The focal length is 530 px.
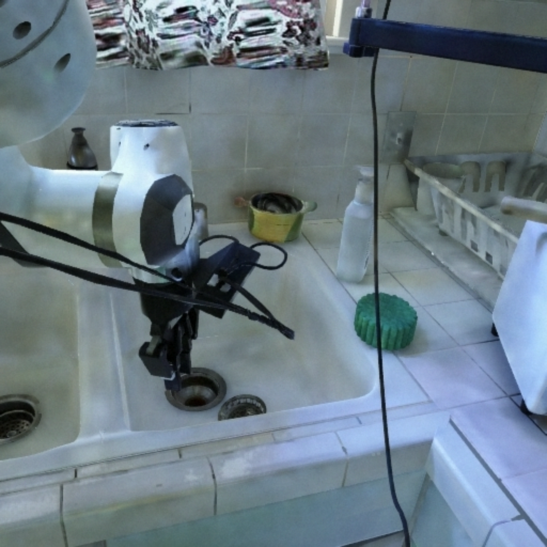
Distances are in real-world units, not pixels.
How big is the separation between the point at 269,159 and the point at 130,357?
0.48 meters

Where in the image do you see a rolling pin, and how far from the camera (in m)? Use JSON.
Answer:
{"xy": [529, 213], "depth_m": 0.686}

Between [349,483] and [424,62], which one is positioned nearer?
[349,483]

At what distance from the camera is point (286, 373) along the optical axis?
3.377ft

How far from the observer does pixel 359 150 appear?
3.701 ft

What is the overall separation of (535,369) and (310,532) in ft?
1.17

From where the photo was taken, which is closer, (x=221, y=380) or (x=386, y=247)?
(x=221, y=380)

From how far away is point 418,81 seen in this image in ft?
3.57

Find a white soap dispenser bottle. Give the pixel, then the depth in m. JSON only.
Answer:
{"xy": [358, 254], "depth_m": 0.924}

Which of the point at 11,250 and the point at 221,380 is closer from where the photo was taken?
the point at 11,250

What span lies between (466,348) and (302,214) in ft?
1.32

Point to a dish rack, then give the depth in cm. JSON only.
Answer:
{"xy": [430, 194], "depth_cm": 114.1}

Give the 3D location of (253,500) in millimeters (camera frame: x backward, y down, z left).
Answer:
(-607, 258, 23)

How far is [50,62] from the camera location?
28.6cm

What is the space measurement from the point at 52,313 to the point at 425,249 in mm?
736

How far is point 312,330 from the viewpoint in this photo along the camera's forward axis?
3.251 ft

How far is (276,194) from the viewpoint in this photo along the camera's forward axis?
1105mm

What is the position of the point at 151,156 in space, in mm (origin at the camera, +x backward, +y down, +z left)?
(-524, -115, 120)

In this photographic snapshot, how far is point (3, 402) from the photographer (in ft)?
3.04

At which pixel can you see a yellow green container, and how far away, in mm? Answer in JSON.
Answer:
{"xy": [292, 231], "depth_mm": 1044}

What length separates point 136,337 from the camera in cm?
104.2
